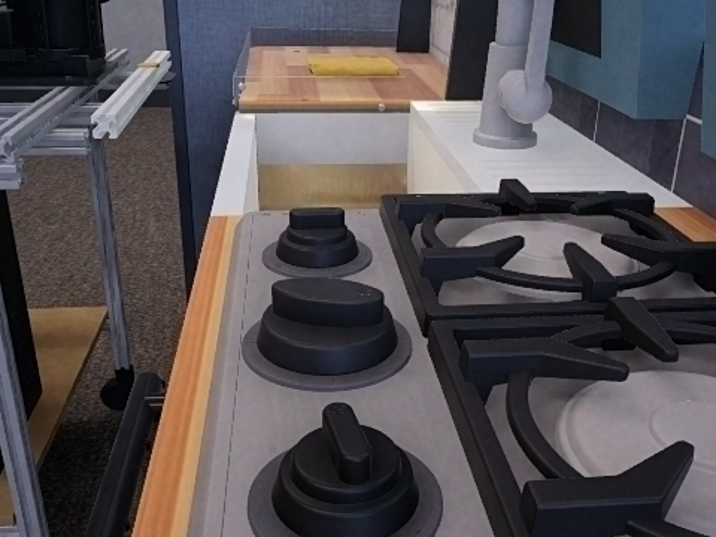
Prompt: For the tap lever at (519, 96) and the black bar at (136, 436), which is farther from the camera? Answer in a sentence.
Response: Looking at the tap lever at (519, 96) and the black bar at (136, 436), the one further back is the tap lever.

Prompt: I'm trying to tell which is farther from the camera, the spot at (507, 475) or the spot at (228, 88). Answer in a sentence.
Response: From the camera's viewpoint, the farther of the spot at (507, 475) and the spot at (228, 88) is the spot at (228, 88).

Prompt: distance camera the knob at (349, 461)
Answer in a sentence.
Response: The estimated depth of the knob at (349, 461) from the camera is 169 mm.

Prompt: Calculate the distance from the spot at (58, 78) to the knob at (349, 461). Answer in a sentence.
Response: The real-world distance between the spot at (58, 78) and the knob at (349, 461) is approximately 699 mm.

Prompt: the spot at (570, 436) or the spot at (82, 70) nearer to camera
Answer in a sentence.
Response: The nearer to the camera, of the spot at (570, 436) and the spot at (82, 70), is the spot at (570, 436).

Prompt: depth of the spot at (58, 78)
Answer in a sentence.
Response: The spot at (58, 78) appears at a camera distance of 757 mm.

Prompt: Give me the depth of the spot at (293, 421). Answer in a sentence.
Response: The spot at (293, 421) lies at roughly 218 mm from the camera.

